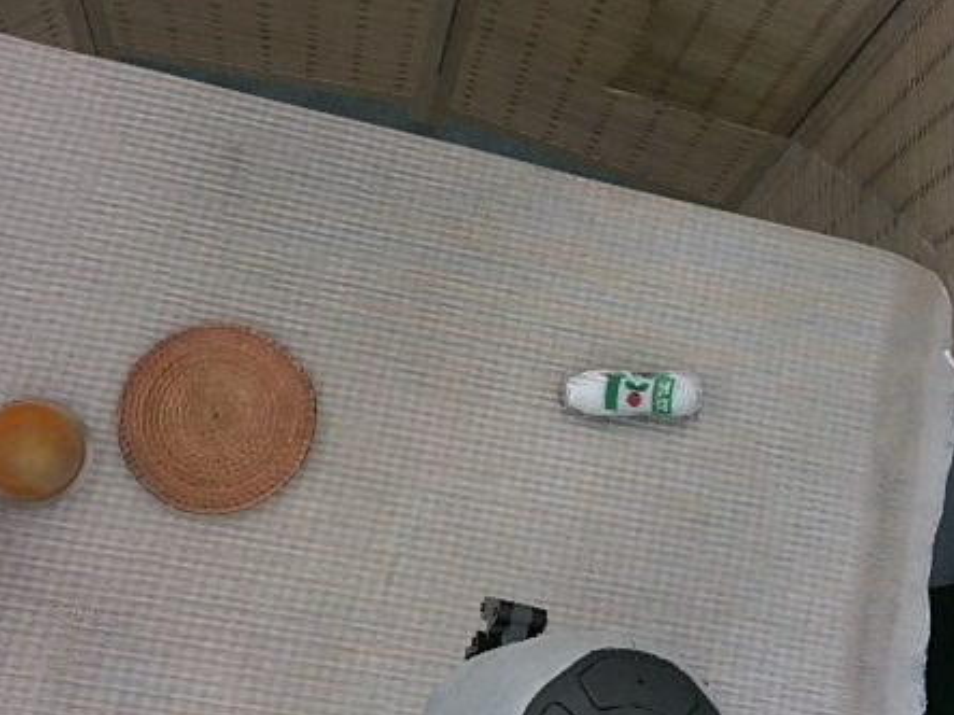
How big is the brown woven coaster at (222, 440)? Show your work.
Real size ≈ 15.8 cm
Edge pixels: (116, 418), (316, 418)
Apparent size = 316 - 116 = 200 px
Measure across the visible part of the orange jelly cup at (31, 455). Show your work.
Real size ≈ 8.9 cm
Edge pixels: (31, 398), (31, 509)
Apparent size = 509 - 398 = 111 px
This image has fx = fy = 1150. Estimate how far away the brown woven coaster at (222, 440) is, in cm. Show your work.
Depth = focal length · real size / apparent size = 1150 · 15.8 / 200 = 90.8 cm
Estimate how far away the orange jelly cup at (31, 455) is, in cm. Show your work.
Depth = focal length · real size / apparent size = 1150 · 8.9 / 111 = 92.2 cm
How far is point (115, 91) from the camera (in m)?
1.002
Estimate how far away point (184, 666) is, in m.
0.895
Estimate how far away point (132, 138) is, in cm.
99.4
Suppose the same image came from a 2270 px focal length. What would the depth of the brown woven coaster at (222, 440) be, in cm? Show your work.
Depth = focal length · real size / apparent size = 2270 · 15.8 / 200 = 179.3 cm
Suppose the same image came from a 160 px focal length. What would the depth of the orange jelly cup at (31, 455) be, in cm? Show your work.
Depth = focal length · real size / apparent size = 160 · 8.9 / 111 = 12.8 cm
